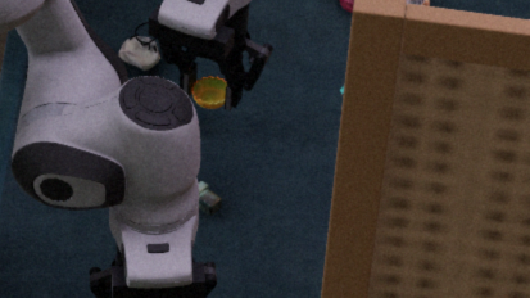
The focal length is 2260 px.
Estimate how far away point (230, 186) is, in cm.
256.8
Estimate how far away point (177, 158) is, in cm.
211.7
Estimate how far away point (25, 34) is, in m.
2.17
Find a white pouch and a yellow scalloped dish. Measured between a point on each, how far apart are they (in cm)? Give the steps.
White pouch: pixel (141, 46), depth ≈ 269.2 cm
Yellow scalloped dish: pixel (203, 91), depth ≈ 259.2 cm
Gap in the image plane ≈ 9.1 cm
Depth gap = 269.2 - 259.2 = 10.0 cm
Straight-line distance = sqrt(gap in the image plane^2 + depth gap^2) = sqrt(9.1^2 + 10.0^2) = 13.5 cm
